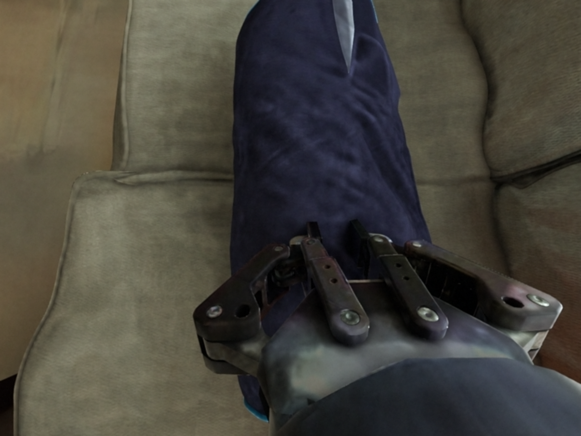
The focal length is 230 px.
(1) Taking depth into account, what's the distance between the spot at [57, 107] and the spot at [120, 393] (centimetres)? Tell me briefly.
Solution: Around 104.4 centimetres.
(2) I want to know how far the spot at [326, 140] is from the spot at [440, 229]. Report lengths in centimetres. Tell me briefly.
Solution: Around 24.2 centimetres, point to point.
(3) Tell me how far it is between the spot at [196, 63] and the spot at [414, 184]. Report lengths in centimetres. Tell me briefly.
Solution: About 35.0 centimetres apart.
